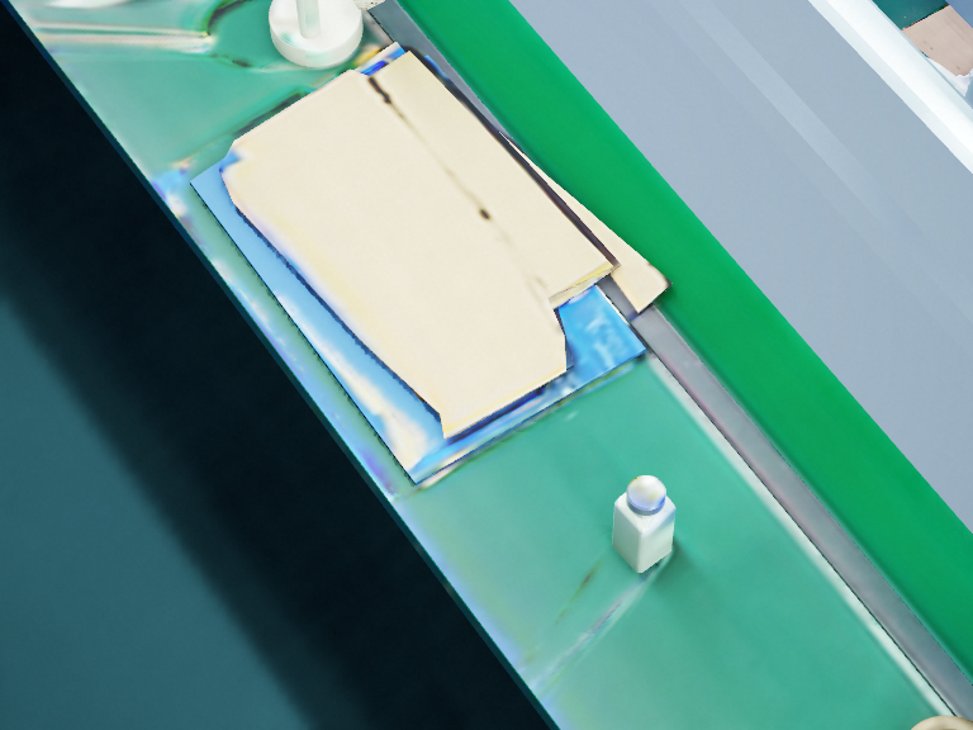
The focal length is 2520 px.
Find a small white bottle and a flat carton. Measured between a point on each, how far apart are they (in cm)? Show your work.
Small white bottle: at (634, 539), depth ≈ 256.1 cm
Flat carton: at (635, 280), depth ≈ 277.9 cm
Gap in the image plane ≈ 27.1 cm
Depth gap = 277.9 − 256.1 = 21.8 cm
Distance = √(gap in the image plane² + depth gap²) = √(27.1² + 21.8²) = 34.8 cm
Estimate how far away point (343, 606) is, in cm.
349.5
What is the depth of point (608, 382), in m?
2.735
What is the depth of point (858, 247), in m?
1.513
